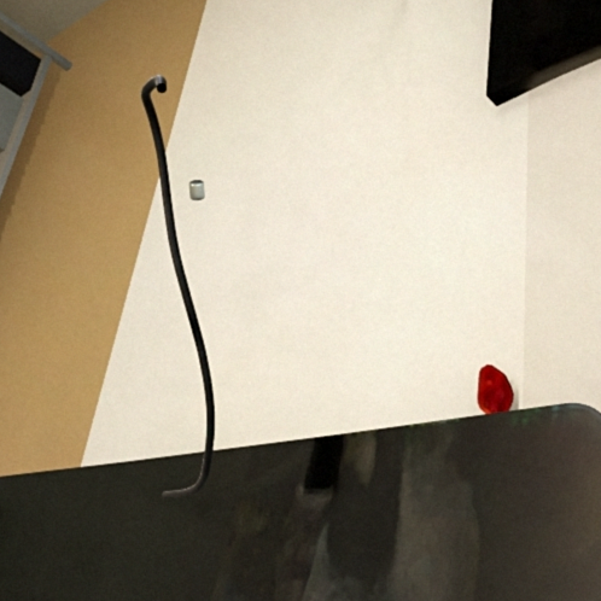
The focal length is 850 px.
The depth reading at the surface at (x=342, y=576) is 562 mm.
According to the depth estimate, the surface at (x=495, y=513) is 506 mm from the camera.
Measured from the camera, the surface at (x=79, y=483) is 812 mm away.
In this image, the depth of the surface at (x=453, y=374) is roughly 1551 mm.
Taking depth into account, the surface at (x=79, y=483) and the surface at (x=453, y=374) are 884 mm apart.
